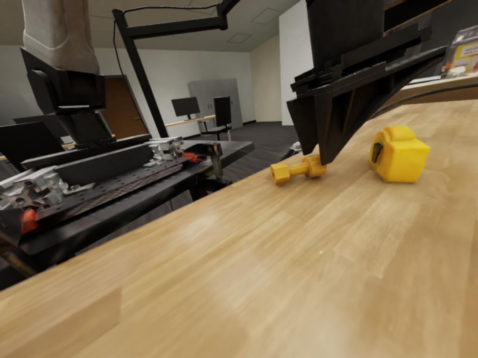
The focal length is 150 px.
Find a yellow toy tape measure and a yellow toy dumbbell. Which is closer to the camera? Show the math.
Yellow toy tape measure: pixel (391, 154), depth ≈ 15.6 cm
Yellow toy dumbbell: pixel (315, 168), depth ≈ 18.6 cm
Depths: 15.6 < 18.6
Answer: yellow toy tape measure
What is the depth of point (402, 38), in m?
0.119
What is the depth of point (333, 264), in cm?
9.8
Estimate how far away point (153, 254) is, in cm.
12.8
